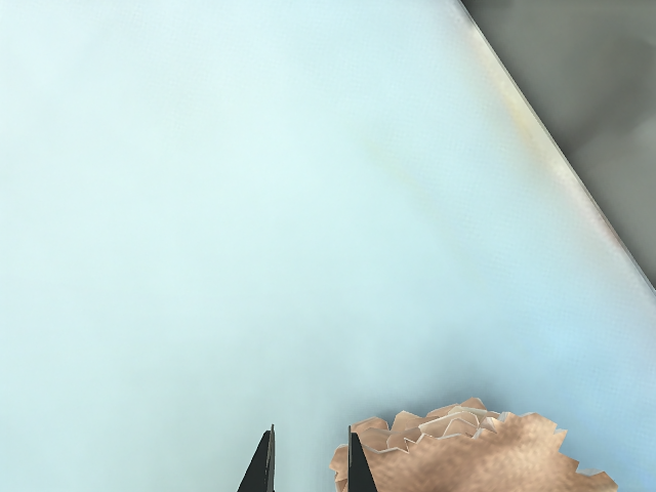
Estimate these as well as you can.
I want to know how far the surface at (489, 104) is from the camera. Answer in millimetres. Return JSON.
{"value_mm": 196}
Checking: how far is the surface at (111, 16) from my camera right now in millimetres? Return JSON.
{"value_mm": 200}
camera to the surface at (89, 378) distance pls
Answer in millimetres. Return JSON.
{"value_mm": 188}
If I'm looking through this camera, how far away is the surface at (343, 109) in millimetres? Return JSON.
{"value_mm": 196}
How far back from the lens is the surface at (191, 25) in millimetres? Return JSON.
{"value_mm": 199}
